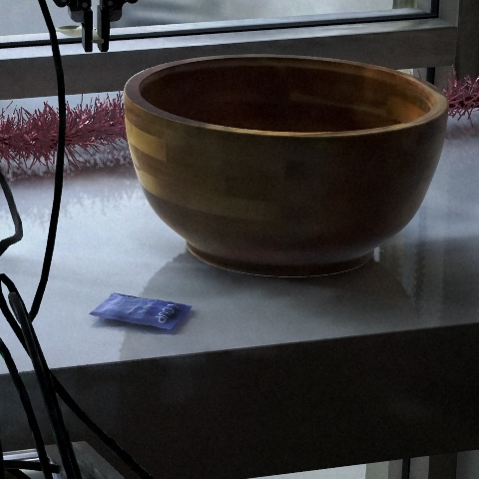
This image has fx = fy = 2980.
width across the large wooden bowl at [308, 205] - 0.27 m
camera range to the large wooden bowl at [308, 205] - 2.60 m
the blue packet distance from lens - 2.55 m
